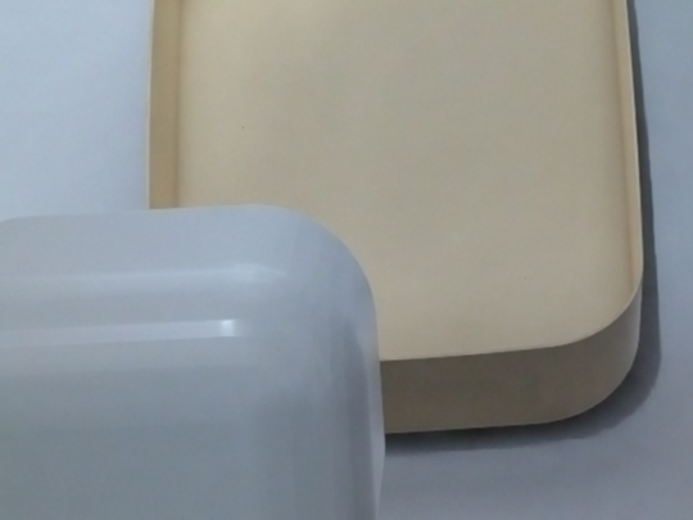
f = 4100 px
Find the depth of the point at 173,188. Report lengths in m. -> 2.1 metres
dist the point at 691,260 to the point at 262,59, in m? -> 0.3 metres
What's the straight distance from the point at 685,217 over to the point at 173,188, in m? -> 0.3 metres
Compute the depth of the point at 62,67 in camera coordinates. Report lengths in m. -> 2.2 metres
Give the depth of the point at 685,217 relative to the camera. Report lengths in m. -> 2.1 metres
